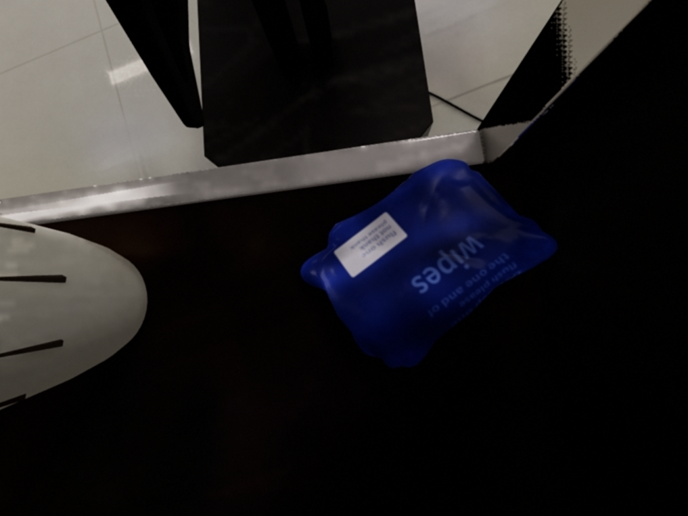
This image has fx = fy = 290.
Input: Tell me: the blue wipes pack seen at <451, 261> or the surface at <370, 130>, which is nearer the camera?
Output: the blue wipes pack seen at <451, 261>
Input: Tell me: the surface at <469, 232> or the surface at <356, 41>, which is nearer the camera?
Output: the surface at <469, 232>
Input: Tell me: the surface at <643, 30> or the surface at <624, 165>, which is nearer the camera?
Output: the surface at <643, 30>
